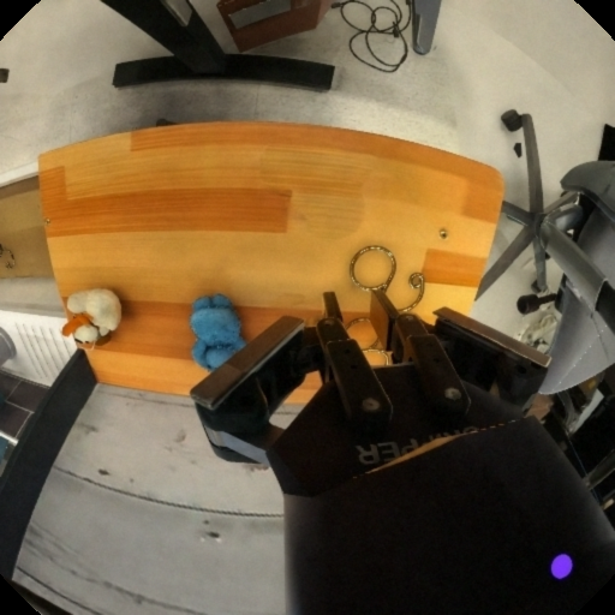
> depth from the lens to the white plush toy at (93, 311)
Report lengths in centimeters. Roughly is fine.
18 centimetres
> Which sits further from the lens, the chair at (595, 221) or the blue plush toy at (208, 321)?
the chair
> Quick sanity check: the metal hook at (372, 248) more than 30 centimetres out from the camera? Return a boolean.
false
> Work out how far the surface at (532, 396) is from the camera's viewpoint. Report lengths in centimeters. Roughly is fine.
8 centimetres
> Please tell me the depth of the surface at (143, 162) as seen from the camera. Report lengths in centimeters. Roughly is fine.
16 centimetres
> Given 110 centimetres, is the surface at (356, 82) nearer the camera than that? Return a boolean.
true
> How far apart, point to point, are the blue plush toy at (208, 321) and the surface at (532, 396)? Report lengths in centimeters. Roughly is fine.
20 centimetres
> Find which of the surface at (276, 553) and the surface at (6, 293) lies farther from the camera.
the surface at (6, 293)
